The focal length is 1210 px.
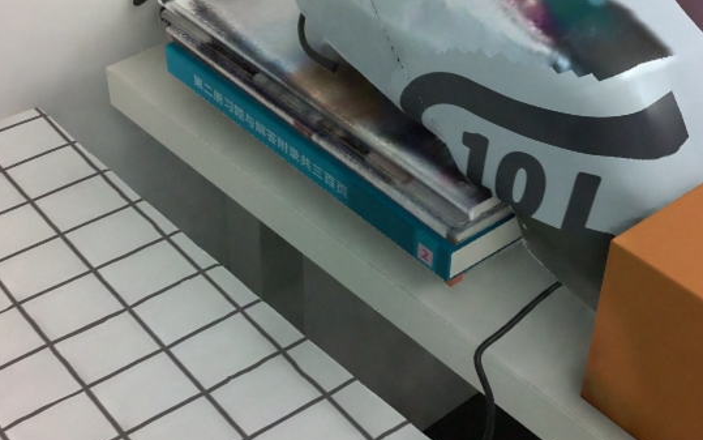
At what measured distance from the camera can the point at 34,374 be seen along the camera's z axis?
63.2cm

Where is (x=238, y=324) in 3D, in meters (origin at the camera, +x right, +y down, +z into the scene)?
(-0.062, 0.057, 0.662)

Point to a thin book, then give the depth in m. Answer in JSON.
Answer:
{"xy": [459, 234], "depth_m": 0.635}

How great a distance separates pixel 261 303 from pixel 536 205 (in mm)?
163

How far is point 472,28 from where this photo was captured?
2.022 ft

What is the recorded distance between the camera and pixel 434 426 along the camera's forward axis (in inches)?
58.44

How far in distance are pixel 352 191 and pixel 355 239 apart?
48 mm

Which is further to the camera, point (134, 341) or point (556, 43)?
point (134, 341)

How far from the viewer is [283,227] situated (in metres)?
0.76

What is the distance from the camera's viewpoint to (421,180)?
0.65 meters

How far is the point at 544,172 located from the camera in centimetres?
61.1

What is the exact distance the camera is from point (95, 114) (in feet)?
2.89

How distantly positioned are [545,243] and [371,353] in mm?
692

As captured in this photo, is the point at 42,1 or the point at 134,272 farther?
the point at 42,1

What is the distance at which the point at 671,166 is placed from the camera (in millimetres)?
605

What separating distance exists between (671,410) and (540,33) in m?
0.19

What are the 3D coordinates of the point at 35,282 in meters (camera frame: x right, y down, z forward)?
(-0.179, 0.035, 0.686)

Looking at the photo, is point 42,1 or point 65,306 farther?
point 42,1

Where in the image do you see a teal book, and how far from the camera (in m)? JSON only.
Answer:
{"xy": [374, 204], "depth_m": 0.668}
